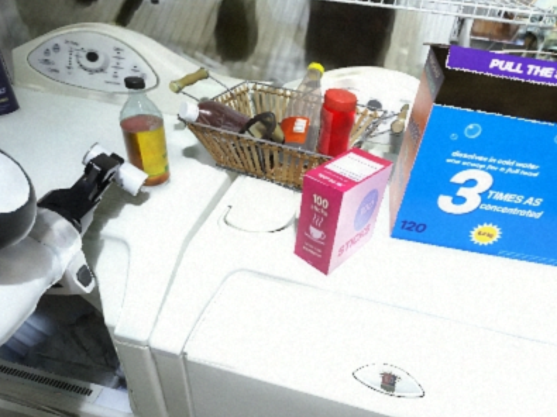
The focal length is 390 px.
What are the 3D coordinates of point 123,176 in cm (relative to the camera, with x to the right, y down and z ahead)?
(-24.2, -4.7, 62.8)

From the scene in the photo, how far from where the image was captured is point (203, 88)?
0.954m

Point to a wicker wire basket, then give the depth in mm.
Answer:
(195, 128), 743 mm

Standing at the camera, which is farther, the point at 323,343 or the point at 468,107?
the point at 468,107

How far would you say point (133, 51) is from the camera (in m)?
0.980

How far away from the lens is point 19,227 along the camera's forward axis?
1.138ft

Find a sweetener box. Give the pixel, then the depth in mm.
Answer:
[325, 219], 525 mm

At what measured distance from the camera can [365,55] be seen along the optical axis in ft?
3.753

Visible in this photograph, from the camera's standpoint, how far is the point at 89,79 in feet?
3.324

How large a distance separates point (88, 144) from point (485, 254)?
80.4 cm

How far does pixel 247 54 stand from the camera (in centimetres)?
121.9

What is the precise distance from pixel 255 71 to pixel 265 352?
952 mm

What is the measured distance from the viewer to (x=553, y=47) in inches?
39.18

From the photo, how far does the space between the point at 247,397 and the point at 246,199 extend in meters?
0.322

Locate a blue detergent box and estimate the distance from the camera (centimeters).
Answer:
(464, 186), 55.5 centimeters

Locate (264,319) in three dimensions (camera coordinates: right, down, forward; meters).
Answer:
(-0.018, 0.161, 0.549)

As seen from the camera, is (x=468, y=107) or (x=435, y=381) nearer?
(x=435, y=381)

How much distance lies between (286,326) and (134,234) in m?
0.286

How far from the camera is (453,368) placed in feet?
1.625
